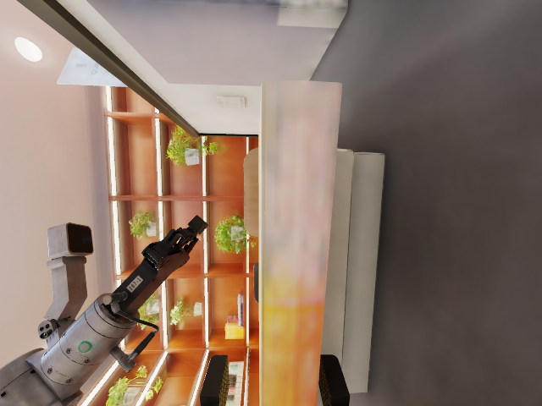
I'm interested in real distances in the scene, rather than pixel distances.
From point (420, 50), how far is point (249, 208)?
830 millimetres

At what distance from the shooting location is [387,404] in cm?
13.3

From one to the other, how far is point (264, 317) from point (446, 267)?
8.2 cm

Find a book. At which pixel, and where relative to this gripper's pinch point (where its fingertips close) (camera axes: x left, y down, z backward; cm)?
[285, 371], offset (-0.3, -2.5, 2.7)

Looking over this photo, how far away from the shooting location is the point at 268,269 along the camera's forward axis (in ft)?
0.20

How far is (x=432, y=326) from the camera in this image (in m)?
0.10

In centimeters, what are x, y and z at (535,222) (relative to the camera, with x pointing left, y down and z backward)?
(-7.8, 0.6, -6.2)

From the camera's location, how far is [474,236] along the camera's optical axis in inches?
3.11

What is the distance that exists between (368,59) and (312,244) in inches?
6.33

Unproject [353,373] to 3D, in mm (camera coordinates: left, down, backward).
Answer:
(-60, 125, -153)

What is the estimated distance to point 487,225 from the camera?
75 mm

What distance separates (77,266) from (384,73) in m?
0.39

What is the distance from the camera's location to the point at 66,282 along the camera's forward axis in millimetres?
253

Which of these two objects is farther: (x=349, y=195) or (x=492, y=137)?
(x=349, y=195)

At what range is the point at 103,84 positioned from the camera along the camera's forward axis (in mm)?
603

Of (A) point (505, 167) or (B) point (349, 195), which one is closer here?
(A) point (505, 167)

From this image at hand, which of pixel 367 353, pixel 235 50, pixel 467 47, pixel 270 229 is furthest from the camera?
pixel 235 50

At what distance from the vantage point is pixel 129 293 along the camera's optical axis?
248mm
